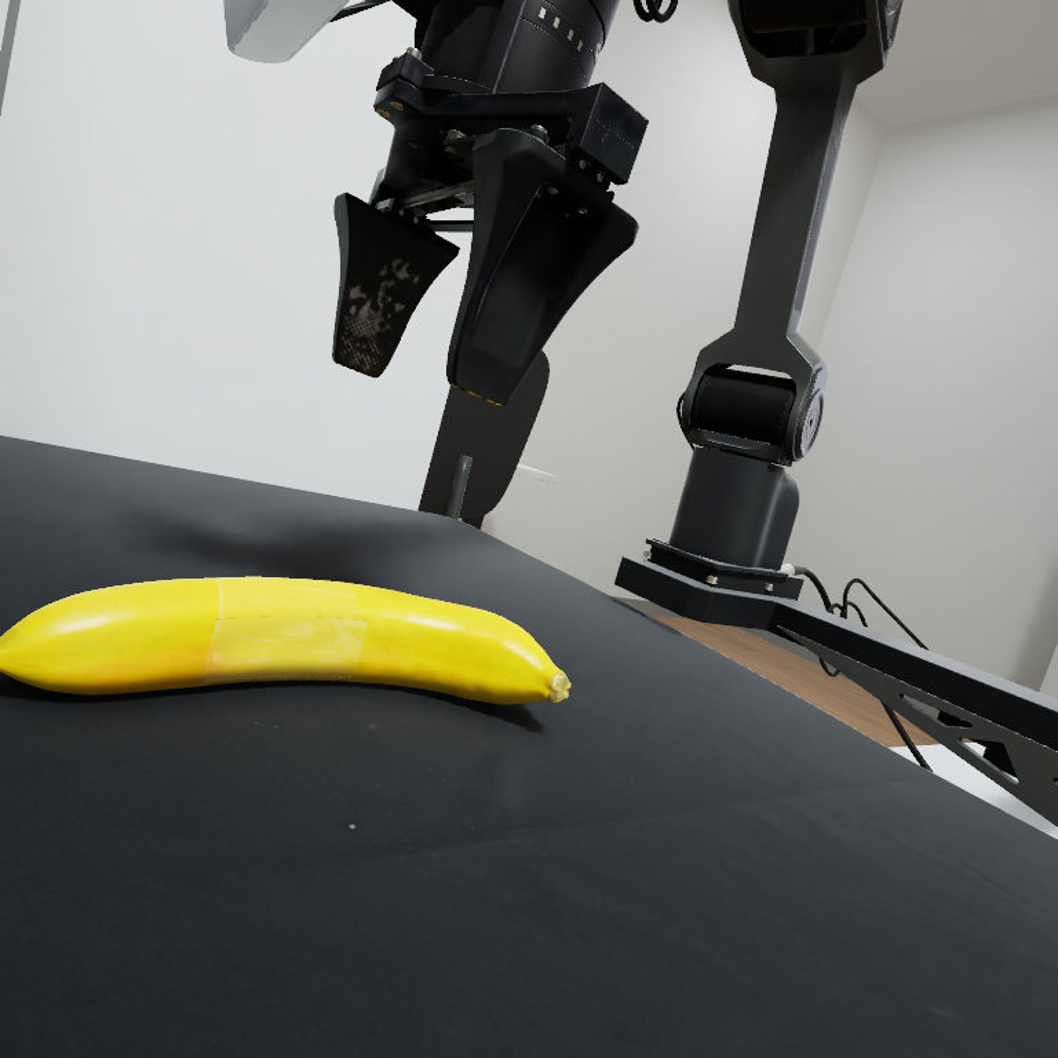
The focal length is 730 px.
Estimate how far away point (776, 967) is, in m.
0.182
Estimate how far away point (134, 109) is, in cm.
56.7
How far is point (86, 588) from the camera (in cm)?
30.3
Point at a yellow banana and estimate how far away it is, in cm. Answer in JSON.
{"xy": [393, 645], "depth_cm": 27.8}
